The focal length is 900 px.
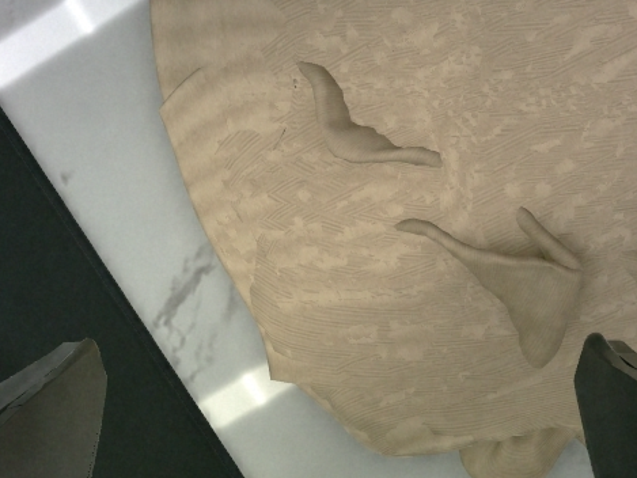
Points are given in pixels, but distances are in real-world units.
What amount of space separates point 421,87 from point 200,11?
0.070 metres

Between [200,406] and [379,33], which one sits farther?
[200,406]

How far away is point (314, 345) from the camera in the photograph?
0.945ft

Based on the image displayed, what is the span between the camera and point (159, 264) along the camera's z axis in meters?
0.292

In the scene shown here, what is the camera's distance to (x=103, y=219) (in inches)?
11.42

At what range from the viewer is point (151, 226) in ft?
0.951

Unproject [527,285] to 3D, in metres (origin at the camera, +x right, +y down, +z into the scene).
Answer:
(0.065, 0.015, 0.277)

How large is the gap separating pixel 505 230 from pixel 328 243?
56mm

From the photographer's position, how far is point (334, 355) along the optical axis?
0.945 ft

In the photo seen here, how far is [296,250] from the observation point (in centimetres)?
28.3

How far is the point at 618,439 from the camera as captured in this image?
0.130 m

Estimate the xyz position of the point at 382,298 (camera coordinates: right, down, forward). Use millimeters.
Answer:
(20, 19, 284)

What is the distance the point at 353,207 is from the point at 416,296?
35 mm

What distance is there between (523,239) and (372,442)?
0.082 metres

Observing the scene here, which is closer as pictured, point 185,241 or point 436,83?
point 436,83

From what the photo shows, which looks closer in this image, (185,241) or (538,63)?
(538,63)

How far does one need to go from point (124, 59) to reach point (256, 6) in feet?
0.150

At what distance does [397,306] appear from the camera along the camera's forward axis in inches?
11.17

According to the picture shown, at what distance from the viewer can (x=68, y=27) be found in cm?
28.2

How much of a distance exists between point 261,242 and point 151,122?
0.051m

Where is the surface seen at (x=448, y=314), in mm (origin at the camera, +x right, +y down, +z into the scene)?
(41, 24, 283)
